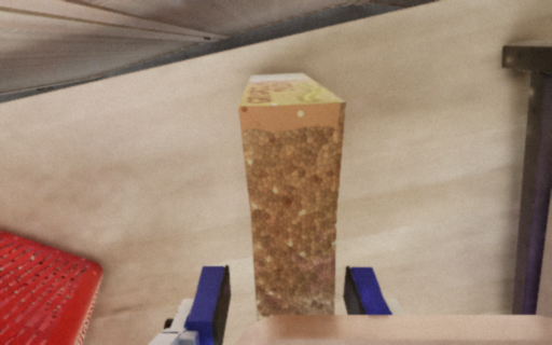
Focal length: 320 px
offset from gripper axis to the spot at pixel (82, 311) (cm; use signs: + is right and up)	[-14, -7]
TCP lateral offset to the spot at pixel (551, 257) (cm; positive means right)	17
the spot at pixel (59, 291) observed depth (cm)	28
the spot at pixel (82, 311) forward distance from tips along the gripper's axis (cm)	5
